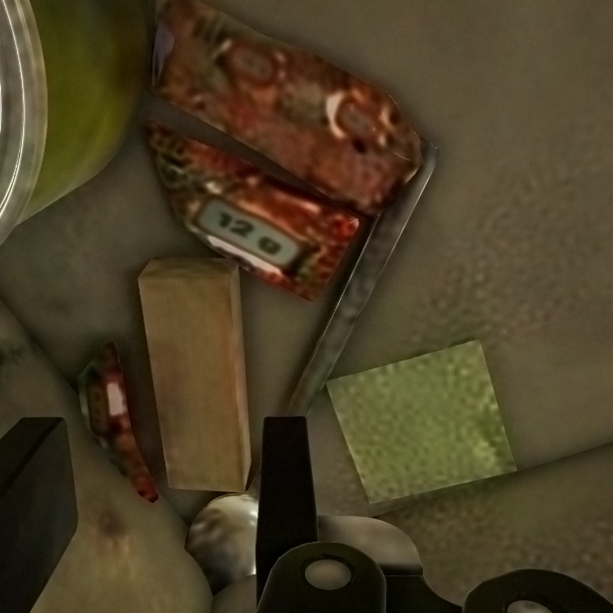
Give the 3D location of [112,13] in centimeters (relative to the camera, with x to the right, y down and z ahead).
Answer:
(-3.9, -5.9, 12.7)

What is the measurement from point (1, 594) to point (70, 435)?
0.116 meters

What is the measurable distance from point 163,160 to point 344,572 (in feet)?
0.399

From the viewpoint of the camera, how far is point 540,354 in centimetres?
18.1

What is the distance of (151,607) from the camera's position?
0.190 m

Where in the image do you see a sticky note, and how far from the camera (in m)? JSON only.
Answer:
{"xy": [386, 421], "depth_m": 0.193}

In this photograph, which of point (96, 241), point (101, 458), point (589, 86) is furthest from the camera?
point (101, 458)

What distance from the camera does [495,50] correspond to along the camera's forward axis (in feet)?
0.479

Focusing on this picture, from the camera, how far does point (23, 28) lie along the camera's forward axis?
0.296 feet

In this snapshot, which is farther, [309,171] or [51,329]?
[51,329]

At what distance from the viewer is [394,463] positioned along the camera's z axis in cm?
20.1

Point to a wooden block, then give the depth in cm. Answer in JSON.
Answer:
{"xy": [178, 291], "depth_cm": 16.4}

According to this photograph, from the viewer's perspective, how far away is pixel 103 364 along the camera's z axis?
0.608 ft

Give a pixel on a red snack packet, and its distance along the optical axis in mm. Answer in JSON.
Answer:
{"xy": [300, 86], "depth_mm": 147}

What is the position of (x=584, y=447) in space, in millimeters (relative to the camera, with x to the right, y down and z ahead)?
(86, 44, 195)

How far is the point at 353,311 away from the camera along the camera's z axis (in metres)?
0.173

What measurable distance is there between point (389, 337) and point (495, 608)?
0.128 metres

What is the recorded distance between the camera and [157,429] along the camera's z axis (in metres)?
0.205

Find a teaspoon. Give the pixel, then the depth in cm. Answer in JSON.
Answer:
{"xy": [405, 202], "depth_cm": 15.9}

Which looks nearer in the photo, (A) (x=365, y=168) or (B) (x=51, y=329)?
(A) (x=365, y=168)

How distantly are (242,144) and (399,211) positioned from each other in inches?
1.72
